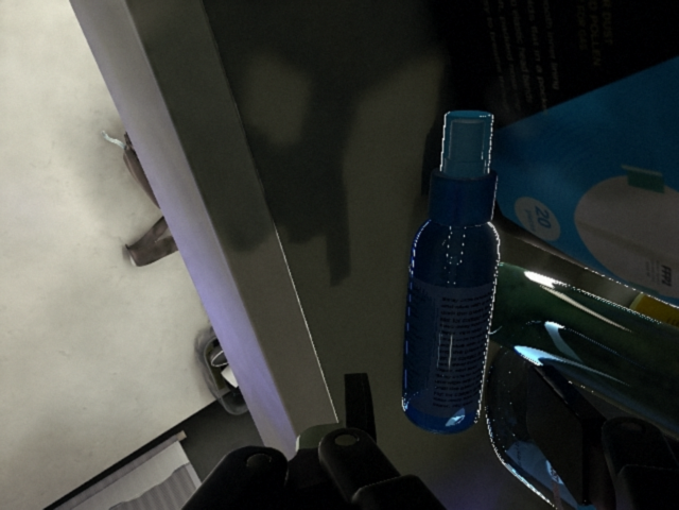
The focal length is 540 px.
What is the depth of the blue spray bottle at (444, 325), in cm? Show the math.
Real span ~ 3.2 cm
Edges: (405, 322), (490, 330)
Span in the image = sqrt((490 - 405)**2 + (330 - 322)**2) = 85 px
Depth = focal length * real span / span in the image = 540 * 3.2 / 85 = 20.3 cm
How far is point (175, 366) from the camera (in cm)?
78.6
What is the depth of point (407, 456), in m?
0.257
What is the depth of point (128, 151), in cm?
57.3
